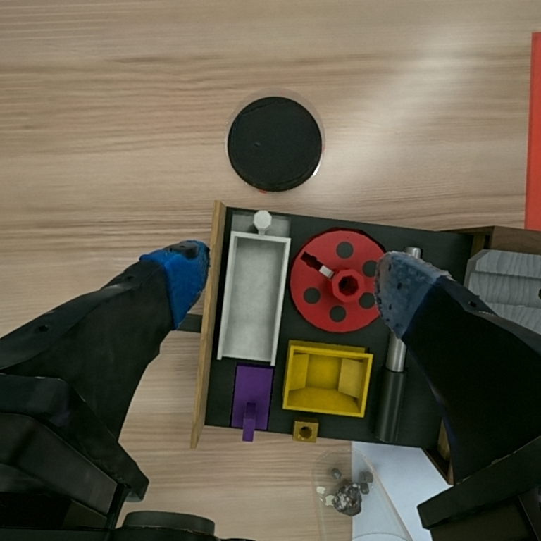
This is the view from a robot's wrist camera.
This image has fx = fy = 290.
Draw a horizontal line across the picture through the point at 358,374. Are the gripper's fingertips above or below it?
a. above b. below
a
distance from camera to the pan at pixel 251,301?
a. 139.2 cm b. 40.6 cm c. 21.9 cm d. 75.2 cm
c
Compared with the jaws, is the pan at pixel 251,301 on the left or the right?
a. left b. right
a
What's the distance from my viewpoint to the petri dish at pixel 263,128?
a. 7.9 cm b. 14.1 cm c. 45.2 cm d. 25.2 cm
d
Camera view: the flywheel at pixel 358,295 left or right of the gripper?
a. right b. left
a
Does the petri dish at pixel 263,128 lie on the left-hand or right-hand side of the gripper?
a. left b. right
a
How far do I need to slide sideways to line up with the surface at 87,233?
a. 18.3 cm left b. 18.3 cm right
a
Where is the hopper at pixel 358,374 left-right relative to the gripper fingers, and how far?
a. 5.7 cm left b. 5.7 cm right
b
